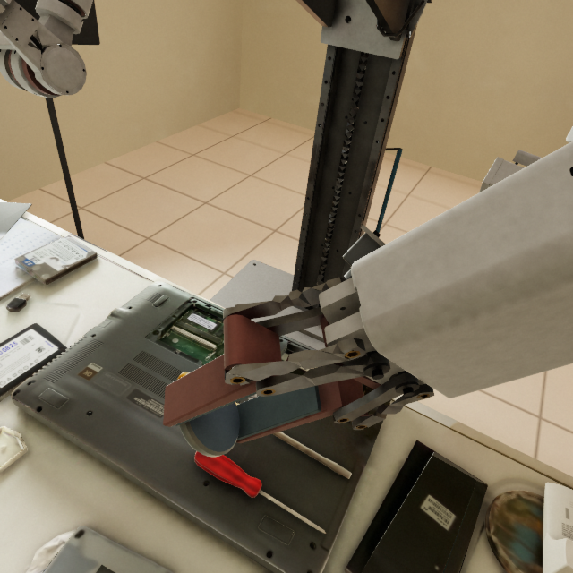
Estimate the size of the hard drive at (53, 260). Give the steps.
Physical size ≈ 9.9 cm
Endpoints: (27, 272), (87, 246)
Size in pixels = √((87 − 27)² + (272 − 246)²) = 65 px
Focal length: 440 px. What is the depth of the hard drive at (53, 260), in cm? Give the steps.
Depth = focal length × physical size ÷ size in pixels = 440 × 9.9 ÷ 65 = 67.0 cm
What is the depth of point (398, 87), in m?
0.778
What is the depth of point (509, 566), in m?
0.420
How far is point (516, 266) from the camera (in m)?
0.126
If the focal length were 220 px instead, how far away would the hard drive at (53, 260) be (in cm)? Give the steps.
Depth = focal length × physical size ÷ size in pixels = 220 × 9.9 ÷ 65 = 33.5 cm
